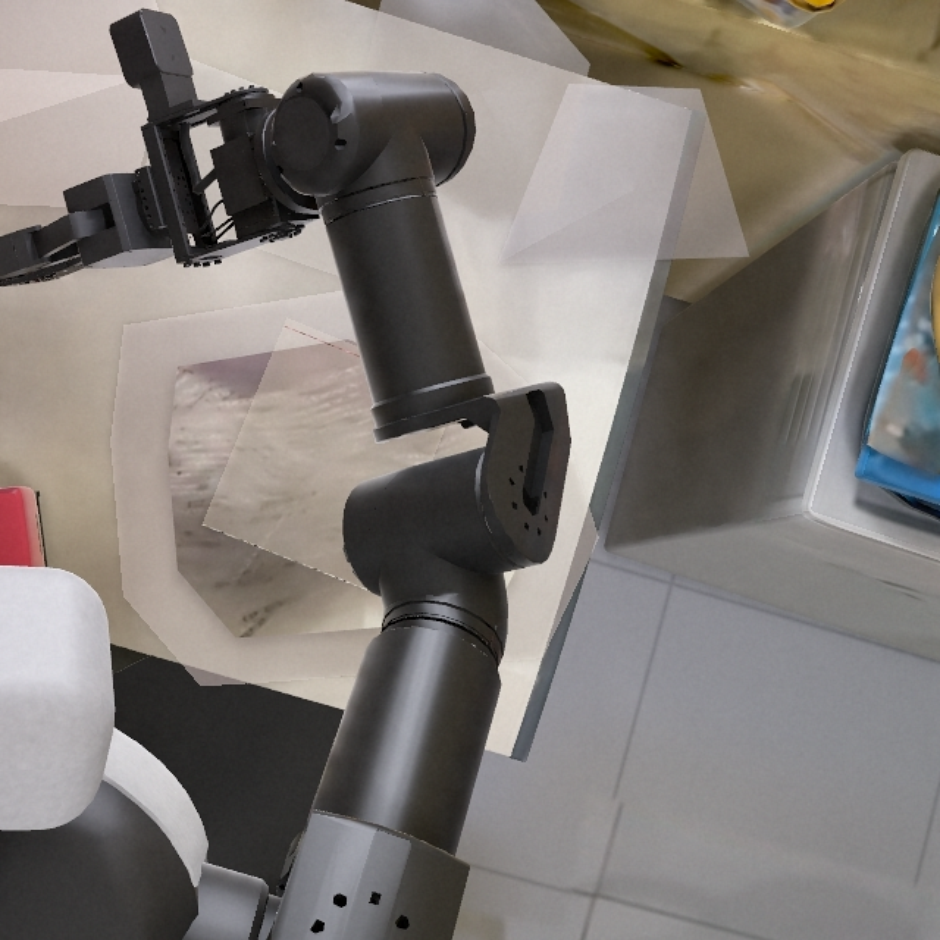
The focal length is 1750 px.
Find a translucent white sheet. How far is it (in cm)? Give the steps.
Pixel: (611, 188)
Edge pixels: (618, 85), (622, 259)
Apparent size = √((622 - 618)² + (259 - 85)²) = 174 px
Actual size ≈ 14.1 cm
Depth = focal length · actual size / apparent size = 1750 · 14.1 / 174 = 141.8 cm
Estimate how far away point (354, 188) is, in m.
1.08
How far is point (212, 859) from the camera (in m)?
1.89
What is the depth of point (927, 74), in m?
1.38
